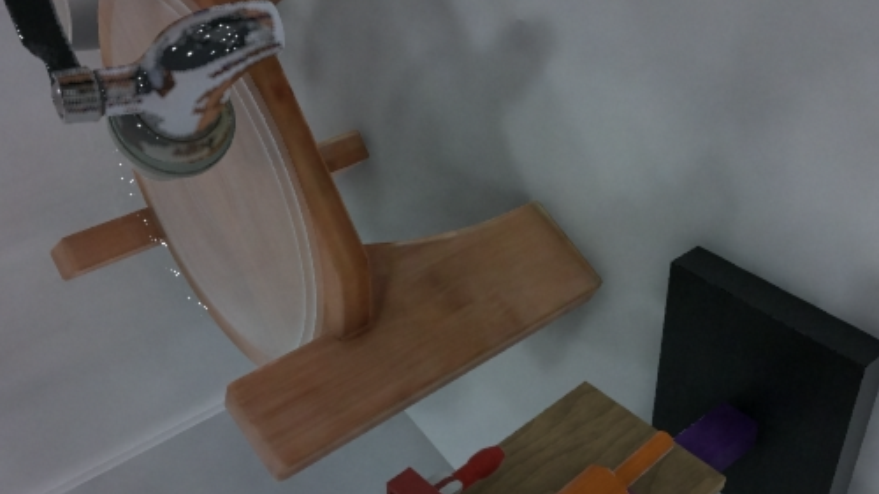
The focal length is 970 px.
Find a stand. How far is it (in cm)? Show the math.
Location: (735, 354)
Endpoints: (660, 351), (859, 454)
Apparent size = √((859 − 660)² + (454 − 351)²) = 224 px
Real size ≈ 7.1 cm
Depth = focal length × real size / apparent size = 970 × 7.1 / 224 = 30.7 cm
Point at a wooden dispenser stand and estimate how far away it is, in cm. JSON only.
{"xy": [450, 289], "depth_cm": 34.1}
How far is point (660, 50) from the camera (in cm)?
29.8
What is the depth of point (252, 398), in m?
0.299
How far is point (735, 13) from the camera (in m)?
0.272
